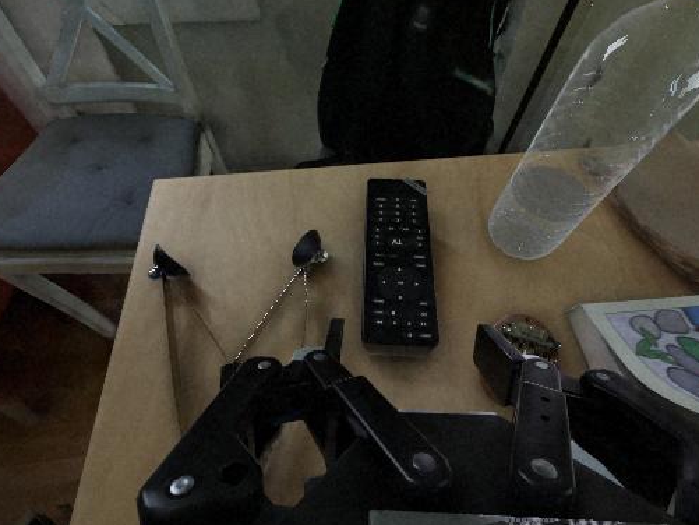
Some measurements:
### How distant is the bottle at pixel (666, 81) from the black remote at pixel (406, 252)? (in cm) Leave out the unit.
16.8

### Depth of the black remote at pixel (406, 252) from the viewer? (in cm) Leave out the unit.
26.0

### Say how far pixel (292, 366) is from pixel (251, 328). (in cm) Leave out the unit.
14.8

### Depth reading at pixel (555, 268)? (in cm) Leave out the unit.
28.3

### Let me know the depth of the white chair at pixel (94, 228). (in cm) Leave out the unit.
63.8

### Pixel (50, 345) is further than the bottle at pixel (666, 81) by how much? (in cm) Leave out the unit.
84.9

